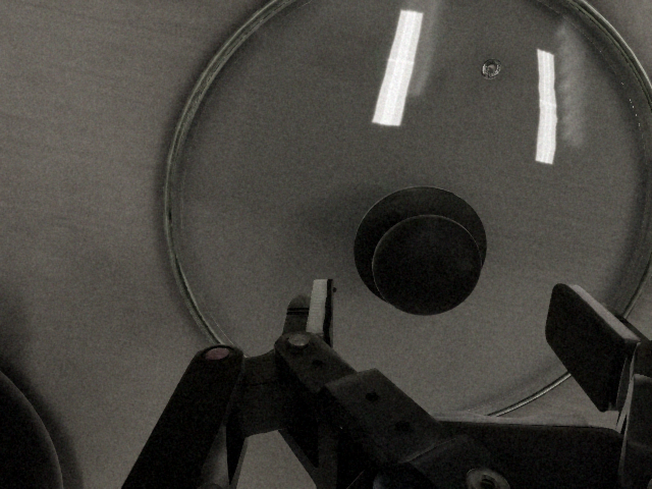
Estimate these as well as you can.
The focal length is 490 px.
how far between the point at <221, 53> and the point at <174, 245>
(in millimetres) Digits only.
95
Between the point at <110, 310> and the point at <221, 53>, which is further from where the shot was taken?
point at <110, 310>
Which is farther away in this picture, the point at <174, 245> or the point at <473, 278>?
point at <174, 245>
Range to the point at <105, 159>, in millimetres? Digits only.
241
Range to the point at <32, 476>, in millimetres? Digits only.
256
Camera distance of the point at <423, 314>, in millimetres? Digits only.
205
